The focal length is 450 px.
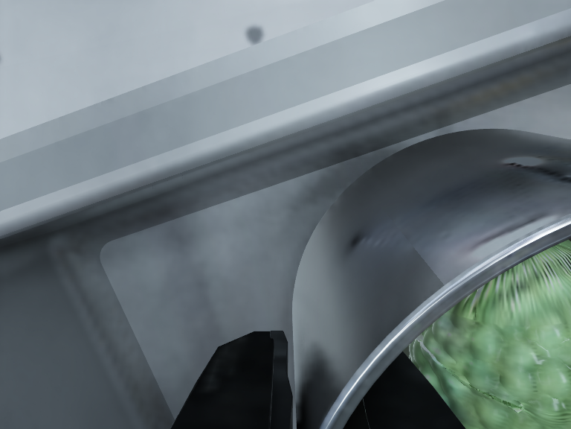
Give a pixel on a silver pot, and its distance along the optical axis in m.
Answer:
(502, 186), 0.059 m

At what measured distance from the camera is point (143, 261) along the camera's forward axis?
14.9 centimetres

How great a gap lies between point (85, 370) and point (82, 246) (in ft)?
0.129

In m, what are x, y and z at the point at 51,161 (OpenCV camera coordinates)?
(-0.040, -0.009, 0.076)

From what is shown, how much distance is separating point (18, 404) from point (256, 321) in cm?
7.2

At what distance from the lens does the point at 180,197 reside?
14.2 centimetres

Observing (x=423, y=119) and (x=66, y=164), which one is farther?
(x=423, y=119)

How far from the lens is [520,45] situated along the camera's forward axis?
71mm

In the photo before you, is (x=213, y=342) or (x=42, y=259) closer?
(x=42, y=259)

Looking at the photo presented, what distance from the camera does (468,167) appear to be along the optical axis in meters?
0.071

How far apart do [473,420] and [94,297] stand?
12.0 cm

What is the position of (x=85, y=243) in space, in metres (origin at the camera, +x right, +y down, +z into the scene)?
(-0.065, 0.009, 0.147)

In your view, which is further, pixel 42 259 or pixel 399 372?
pixel 42 259

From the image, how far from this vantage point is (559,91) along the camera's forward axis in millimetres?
137

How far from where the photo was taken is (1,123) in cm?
7.6

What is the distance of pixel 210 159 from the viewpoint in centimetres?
7.6

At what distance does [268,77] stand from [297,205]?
0.074 metres

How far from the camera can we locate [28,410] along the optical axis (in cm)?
11.8
